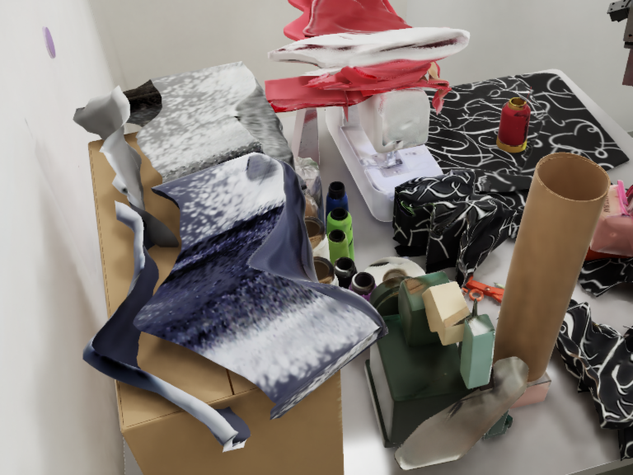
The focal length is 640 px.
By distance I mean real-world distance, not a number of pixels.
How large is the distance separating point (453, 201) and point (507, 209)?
0.338 feet

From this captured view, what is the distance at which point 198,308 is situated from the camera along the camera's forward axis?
53.6 centimetres

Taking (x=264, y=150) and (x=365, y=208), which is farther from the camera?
(x=365, y=208)

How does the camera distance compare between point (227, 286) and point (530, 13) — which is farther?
point (530, 13)

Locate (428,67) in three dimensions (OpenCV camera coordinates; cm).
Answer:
(17.0, -26.0, 97.0)

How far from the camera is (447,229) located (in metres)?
0.996

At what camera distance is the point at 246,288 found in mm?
549

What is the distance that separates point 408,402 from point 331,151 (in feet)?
2.205

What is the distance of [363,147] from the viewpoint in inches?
45.86

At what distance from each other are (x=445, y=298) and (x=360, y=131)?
1.833ft

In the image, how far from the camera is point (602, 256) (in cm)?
103.2

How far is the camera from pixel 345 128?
121.0cm

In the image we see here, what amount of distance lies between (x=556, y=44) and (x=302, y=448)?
1.947 metres

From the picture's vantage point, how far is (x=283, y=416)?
1.848 ft

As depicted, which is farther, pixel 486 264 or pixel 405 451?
pixel 486 264

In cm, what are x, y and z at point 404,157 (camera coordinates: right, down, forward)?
(15.7, -14.4, 113.9)

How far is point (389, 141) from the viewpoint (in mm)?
1022
